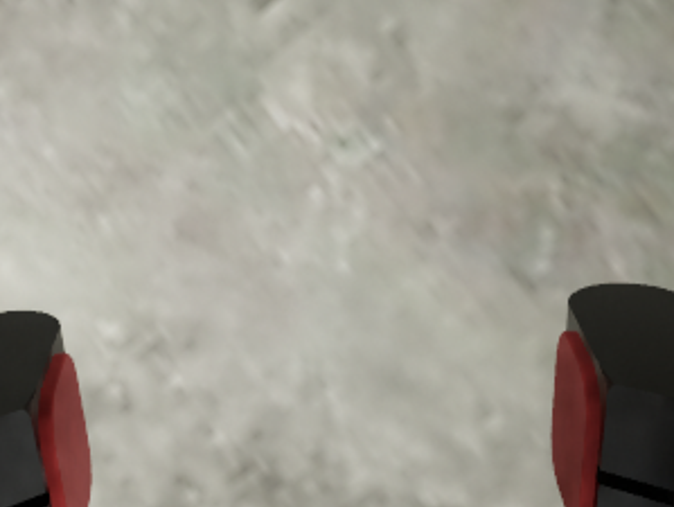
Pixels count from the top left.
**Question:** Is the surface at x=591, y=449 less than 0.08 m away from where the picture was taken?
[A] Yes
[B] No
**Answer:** [B] No

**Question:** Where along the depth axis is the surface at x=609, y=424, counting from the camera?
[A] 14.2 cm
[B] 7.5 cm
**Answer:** [A] 14.2 cm

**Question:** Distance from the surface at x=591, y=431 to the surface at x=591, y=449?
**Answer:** 0.4 cm

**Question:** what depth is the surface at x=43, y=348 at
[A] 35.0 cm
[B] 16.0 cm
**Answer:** [B] 16.0 cm

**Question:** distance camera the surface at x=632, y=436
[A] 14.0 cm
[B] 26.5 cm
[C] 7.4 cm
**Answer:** [A] 14.0 cm

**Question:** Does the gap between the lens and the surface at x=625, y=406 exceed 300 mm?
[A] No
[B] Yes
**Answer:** [A] No

